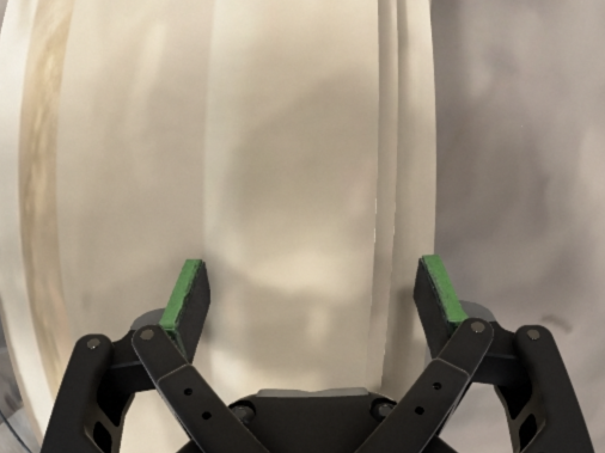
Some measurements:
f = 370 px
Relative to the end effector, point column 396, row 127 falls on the right.
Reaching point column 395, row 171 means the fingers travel 3.6 cm to the right, 3.7 cm up and 1.2 cm forward.
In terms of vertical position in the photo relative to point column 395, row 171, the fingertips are further down.
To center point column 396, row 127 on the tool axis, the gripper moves 3.7 cm to the right and 5.4 cm up.
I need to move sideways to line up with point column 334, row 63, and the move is 0.9 cm to the right.
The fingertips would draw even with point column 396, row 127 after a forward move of 2.0 cm.
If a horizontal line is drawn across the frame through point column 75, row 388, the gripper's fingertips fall above it.
